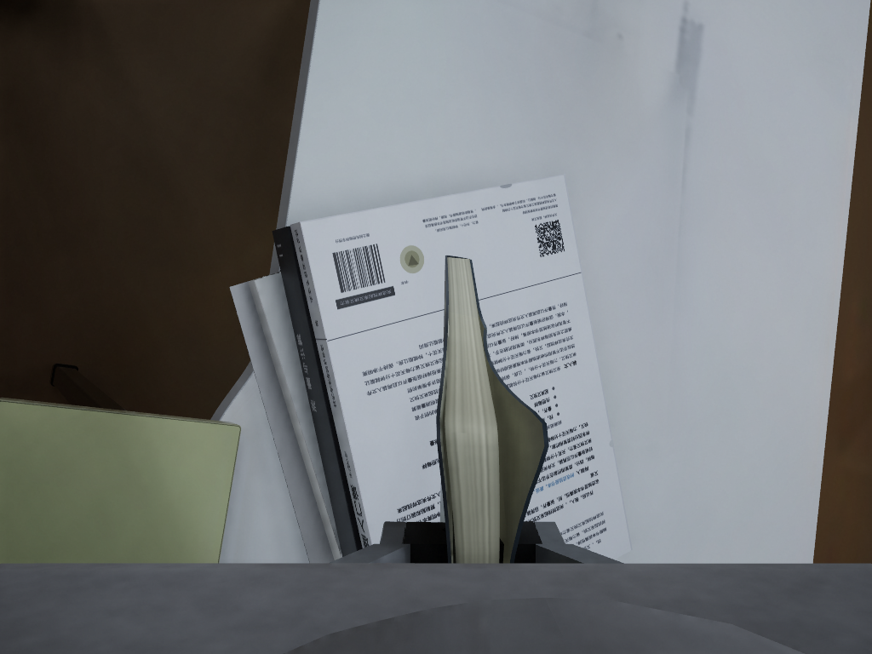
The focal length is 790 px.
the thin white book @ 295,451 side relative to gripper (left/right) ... left
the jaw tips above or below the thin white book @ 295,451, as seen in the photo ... below
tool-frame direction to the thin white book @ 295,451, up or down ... down
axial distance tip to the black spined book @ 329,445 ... 25.9 cm
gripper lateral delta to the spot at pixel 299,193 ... left: 8.8 cm
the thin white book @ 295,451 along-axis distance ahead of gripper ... 28.0 cm
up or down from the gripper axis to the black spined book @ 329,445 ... down
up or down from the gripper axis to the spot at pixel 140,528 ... down
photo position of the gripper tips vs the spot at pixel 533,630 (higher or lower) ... higher
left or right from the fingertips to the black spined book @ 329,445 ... left
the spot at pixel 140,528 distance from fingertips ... 28.0 cm
